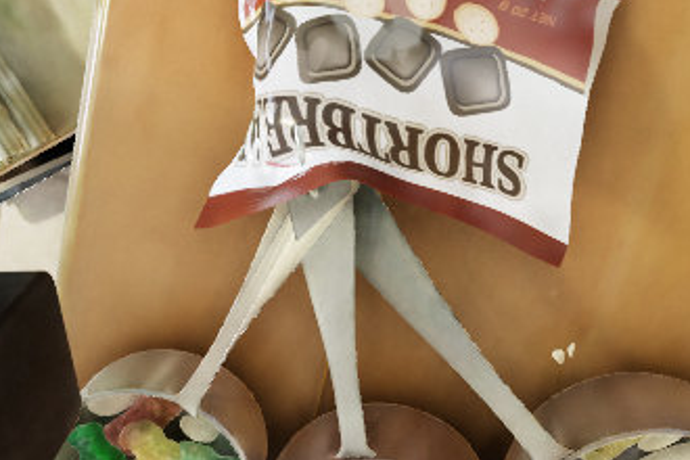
- The yellow jelly sweet seen at [139, 440] is on the left or the right of the end effector? Reply in plain English.
- For alignment with the yellow jelly sweet seen at [139, 440], the direction of travel is left.
- Is the surface at [686, 400] leftwards compared to the claw? Return a boolean.
- False
- For a straight-on approach to the snack wrapper seen at [404, 86], what lateral and vertical repositioning does the gripper need first? Reply in plain English.
- The in-plane displacement between the gripper axis and the snack wrapper seen at [404, 86] amounts to 3 millimeters to the left and 6 millimeters up.
